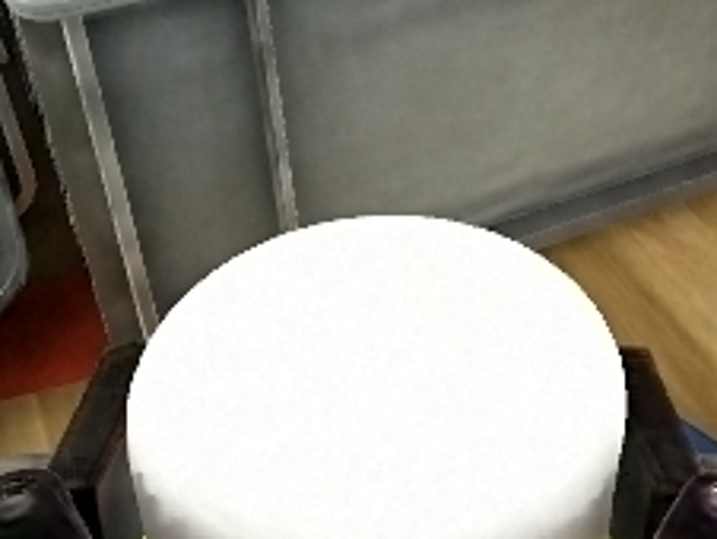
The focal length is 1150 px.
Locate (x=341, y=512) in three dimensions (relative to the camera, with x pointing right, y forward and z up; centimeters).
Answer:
(-0.2, 13.5, -2.8)

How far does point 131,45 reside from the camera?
27.6 centimetres

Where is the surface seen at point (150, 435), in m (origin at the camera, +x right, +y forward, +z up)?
(-0.026, 0.146, -0.021)

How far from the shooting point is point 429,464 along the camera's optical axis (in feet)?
0.458

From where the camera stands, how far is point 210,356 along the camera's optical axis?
154 mm

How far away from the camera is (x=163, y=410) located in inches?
5.82

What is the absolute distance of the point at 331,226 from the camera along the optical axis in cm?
17.2

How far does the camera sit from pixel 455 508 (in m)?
0.135

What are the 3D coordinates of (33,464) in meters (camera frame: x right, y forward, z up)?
(-0.042, 0.152, -0.025)

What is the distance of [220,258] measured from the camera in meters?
0.326

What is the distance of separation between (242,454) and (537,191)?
0.234m

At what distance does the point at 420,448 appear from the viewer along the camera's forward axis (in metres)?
0.141

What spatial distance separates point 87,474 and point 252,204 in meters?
0.181

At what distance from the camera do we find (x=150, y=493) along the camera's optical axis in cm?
14.3

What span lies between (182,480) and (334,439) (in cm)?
1.9
